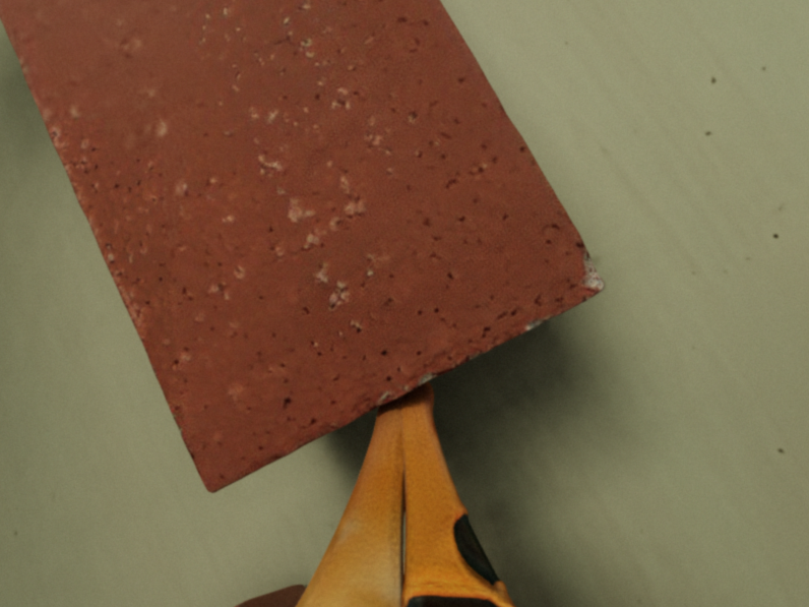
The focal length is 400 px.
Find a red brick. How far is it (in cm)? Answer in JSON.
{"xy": [242, 154], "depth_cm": 11.1}
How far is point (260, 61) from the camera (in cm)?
11.2
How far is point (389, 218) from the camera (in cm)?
10.5
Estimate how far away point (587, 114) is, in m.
0.17
